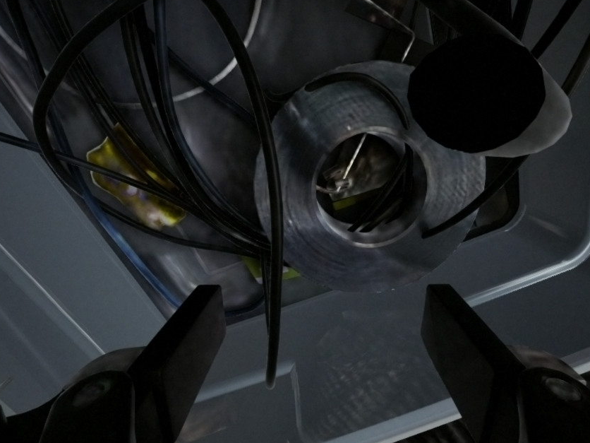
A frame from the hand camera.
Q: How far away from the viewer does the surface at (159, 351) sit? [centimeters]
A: The camera is 6.4cm from the surface at (159, 351).
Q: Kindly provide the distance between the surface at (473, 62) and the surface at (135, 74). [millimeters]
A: I get 185mm.
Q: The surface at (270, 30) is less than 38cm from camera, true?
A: yes
